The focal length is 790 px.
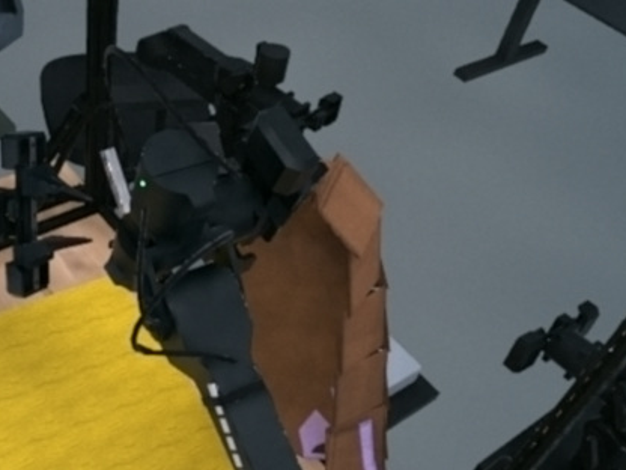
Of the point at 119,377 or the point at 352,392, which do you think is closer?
the point at 352,392

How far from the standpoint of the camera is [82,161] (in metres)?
2.032

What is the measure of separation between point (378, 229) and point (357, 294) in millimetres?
68

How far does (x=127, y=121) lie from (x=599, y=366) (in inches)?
64.74

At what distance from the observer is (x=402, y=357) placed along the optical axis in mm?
1341

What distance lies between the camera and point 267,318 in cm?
97.1

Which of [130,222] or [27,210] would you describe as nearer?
[130,222]

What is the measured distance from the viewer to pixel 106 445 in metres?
1.009

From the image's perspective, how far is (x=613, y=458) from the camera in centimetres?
116.7

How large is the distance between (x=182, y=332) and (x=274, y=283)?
359 mm

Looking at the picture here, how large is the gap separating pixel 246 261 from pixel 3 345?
0.539 metres

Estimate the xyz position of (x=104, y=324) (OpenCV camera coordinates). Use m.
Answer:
(-0.313, 0.134, 1.154)

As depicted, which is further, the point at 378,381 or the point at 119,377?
the point at 119,377

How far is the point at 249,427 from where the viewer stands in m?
0.577

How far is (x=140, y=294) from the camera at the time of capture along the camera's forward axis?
525 mm

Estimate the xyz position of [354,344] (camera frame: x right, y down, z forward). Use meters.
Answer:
(0.043, 0.115, 0.834)

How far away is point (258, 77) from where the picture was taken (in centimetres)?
147.8
